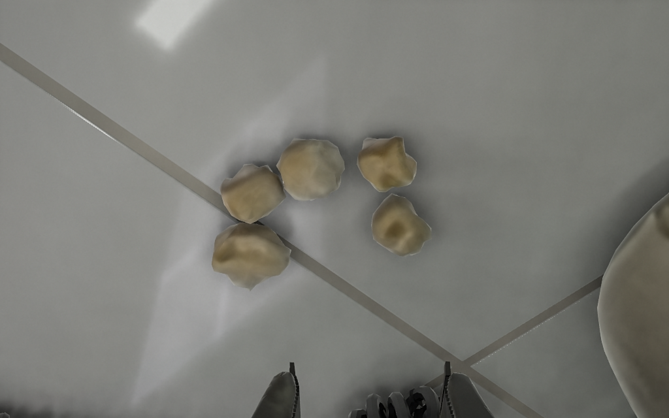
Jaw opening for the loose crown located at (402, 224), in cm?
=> roughly 1.3 cm
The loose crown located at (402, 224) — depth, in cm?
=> It's about 15.9 cm away.
